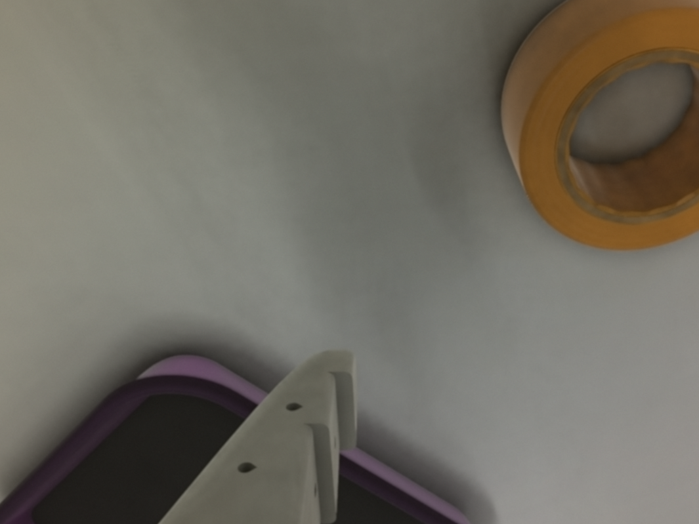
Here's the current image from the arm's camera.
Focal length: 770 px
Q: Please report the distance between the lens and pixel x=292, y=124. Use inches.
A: 5 in.
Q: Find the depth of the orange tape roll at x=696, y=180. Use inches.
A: 5 in.
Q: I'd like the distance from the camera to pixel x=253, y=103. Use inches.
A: 5 in.
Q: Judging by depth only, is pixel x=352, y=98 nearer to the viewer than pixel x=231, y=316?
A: Yes.
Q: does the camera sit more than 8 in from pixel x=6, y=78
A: No.
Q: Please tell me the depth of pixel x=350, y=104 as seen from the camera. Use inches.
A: 5 in.
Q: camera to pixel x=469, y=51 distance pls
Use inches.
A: 5 in.
